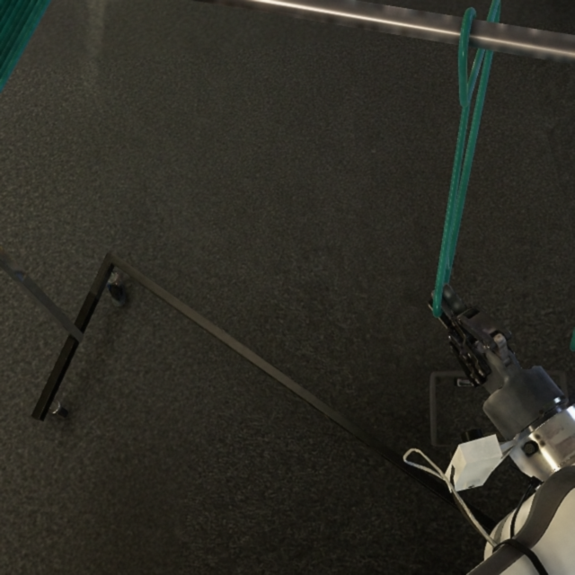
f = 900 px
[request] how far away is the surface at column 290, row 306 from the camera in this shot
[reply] 2.53 meters.
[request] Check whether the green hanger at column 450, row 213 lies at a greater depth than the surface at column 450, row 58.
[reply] No.
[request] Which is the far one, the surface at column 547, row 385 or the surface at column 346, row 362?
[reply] The surface at column 346, row 362.
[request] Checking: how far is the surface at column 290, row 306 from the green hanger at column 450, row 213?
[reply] 1.61 meters.
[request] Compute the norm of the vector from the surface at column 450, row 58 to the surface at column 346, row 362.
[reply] 1.04 meters.
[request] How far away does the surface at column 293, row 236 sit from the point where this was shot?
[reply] 2.62 meters.
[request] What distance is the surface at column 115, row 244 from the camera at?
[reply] 2.71 meters.
